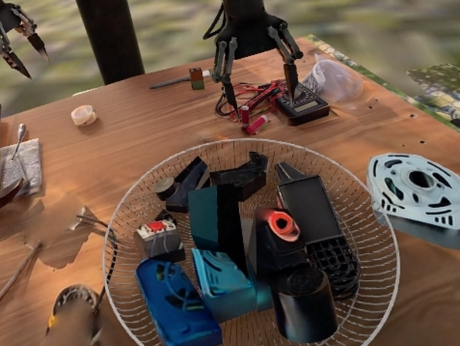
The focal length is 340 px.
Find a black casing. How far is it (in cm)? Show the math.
Pixel: (279, 273)
Edges: (270, 207), (304, 343)
Apparent size = √((304 - 270)² + (343 - 207)²) = 140 px
Actual size ≈ 15.0 cm
Distance from the camera = focal length · actual size / apparent size = 340 · 15.0 / 140 = 36.4 cm
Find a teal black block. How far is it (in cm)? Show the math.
Pixel: (225, 258)
Edges: (207, 187), (231, 318)
Apparent size = √((231 - 207)² + (318 - 187)²) = 133 px
Actual size ≈ 15.8 cm
Distance from the camera = focal length · actual size / apparent size = 340 · 15.8 / 133 = 40.4 cm
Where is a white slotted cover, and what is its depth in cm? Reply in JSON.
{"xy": [427, 185], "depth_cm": 48.9}
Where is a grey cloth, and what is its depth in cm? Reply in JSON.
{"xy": [7, 172], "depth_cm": 63.2}
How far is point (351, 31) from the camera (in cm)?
196.8
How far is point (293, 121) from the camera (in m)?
0.633
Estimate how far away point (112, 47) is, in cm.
91.8
